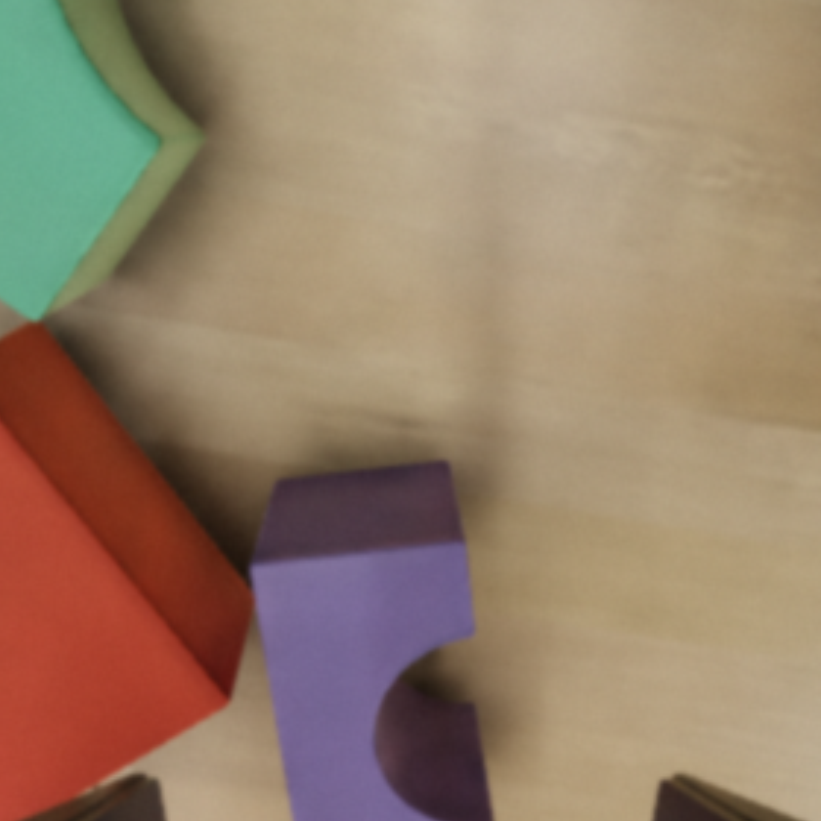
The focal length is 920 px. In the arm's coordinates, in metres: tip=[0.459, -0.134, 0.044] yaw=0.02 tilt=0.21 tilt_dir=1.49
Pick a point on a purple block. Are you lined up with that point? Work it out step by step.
Purple block: pixel (409, 796)
Where the gripper would land: (398, 549)
Offset right in the picture ≈ 0.002 m
Offset up in the picture ≈ -0.050 m
Picture right, in the arm's axes = (cos(yaw), sin(yaw)) = (cos(0.02), sin(0.02)) = (1.000, 0.020)
Picture up, in the arm's axes = (-sin(yaw), cos(yaw)) = (-0.020, 1.000)
Move = offset right * picture right + offset up * picture up = 0.002 * (1.000, 0.020) + (-0.050) * (-0.020, 1.000) = (0.003, -0.050) m
Goal = tip + move = (0.459, -0.134) + (0.003, -0.050) = (0.462, -0.184) m
Length of the move = sqrt(0.003^2 + (-0.050)^2) = 0.050 m
Lined up (within 0.02 m)? 0.050 >= 0.02, so no
